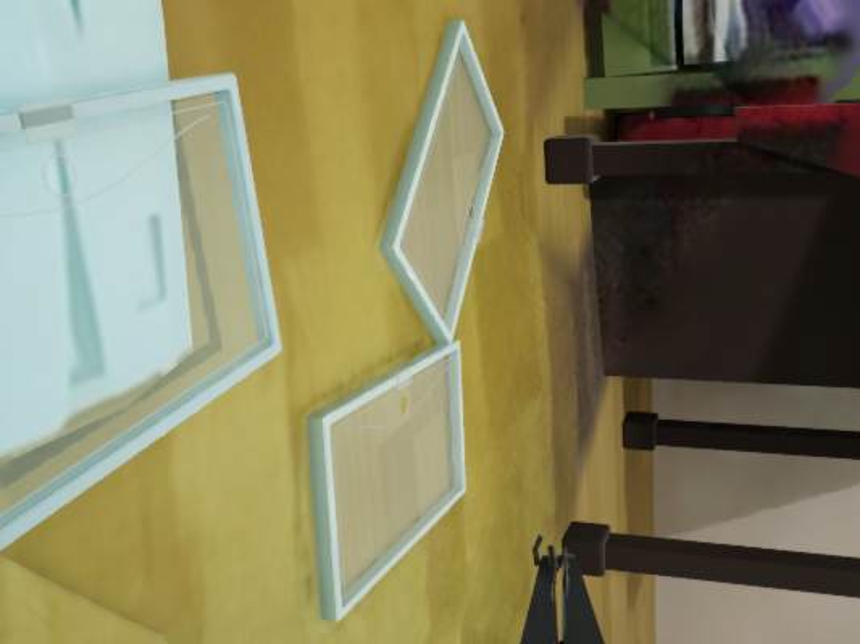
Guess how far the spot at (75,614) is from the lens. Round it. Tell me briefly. Looks like 0.38m.
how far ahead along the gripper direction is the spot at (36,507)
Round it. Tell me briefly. Roughly 0.13m ahead of the tips.
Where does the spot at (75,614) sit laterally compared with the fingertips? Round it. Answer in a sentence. It comes to 0.18m left.
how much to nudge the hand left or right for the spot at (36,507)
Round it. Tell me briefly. 0.17m left, approximately.
